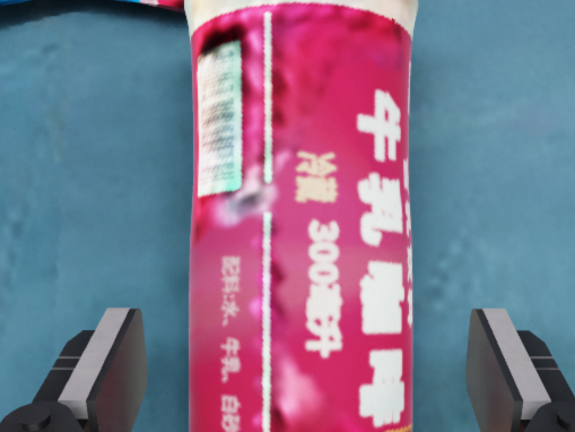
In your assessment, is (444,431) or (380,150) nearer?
(380,150)

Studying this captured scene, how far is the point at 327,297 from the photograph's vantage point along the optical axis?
0.15 m

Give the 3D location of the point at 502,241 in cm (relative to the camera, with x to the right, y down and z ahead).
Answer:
(6.0, 0.7, 20.4)

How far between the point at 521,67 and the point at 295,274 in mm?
104

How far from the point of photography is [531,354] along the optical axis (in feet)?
0.50

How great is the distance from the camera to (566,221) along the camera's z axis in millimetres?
204

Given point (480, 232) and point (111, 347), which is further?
point (480, 232)

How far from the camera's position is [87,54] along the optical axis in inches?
8.43

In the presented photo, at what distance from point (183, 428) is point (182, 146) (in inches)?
3.04

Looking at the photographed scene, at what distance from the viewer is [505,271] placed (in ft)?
0.66

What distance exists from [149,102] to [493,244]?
0.10 metres

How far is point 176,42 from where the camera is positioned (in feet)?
0.70

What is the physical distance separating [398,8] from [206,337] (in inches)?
3.35

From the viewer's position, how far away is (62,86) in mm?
213

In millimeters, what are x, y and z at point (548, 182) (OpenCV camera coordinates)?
(73, -9, 206)

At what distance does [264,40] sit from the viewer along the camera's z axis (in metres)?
0.16

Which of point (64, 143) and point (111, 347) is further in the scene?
point (64, 143)
